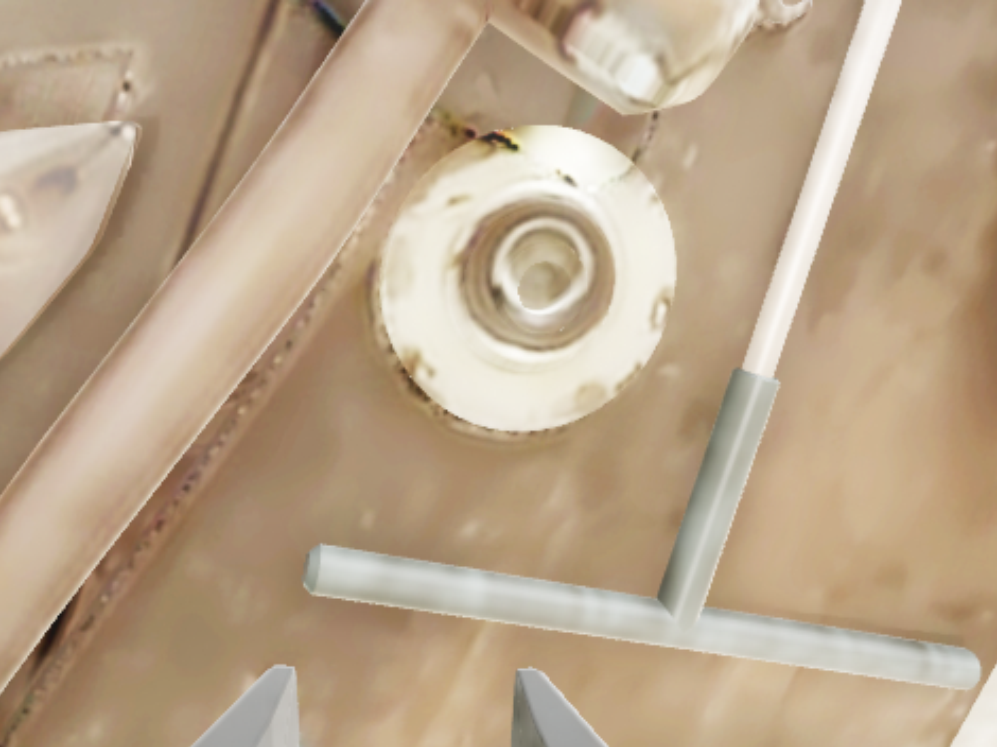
From the image, the width of the round metal bearing plate is estimated at 64 mm.
Relative to the camera, the round metal bearing plate sits at a depth of 169 mm.
